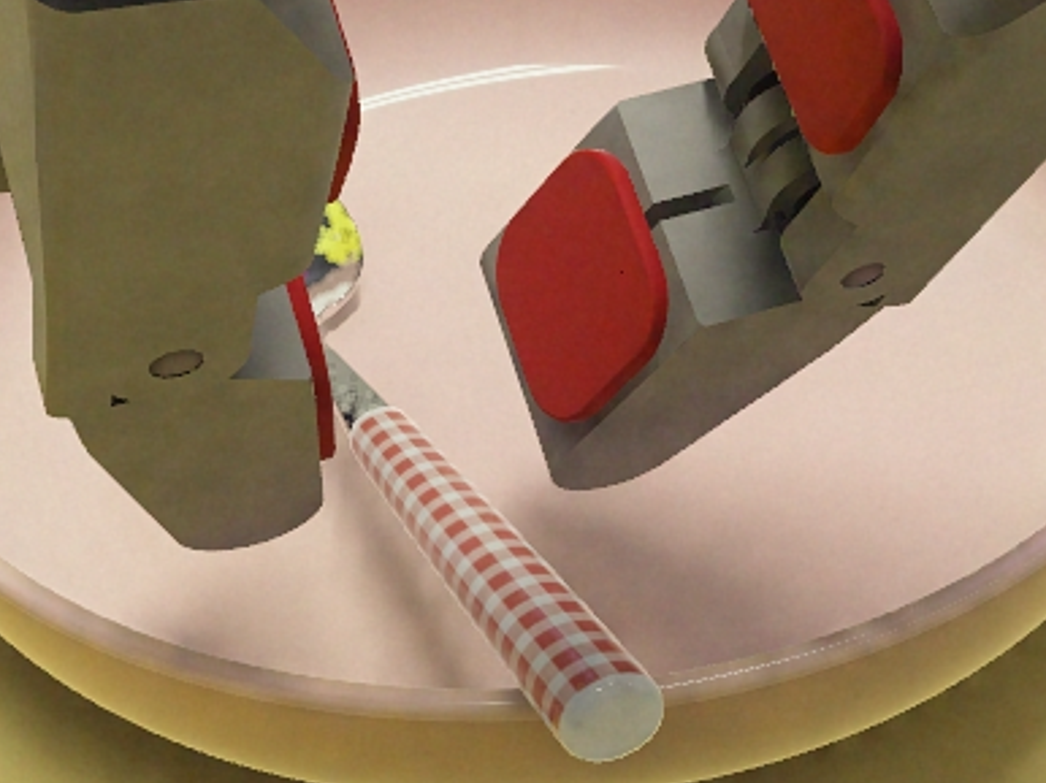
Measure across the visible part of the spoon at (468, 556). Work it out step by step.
Real size ≈ 1.2 cm
Edge pixels: (441, 580), (509, 521)
Apparent size = √((509 - 441)² + (580 - 521)²) = 90 px
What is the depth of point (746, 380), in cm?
30.0
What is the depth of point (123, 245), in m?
0.217
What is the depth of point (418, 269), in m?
0.397
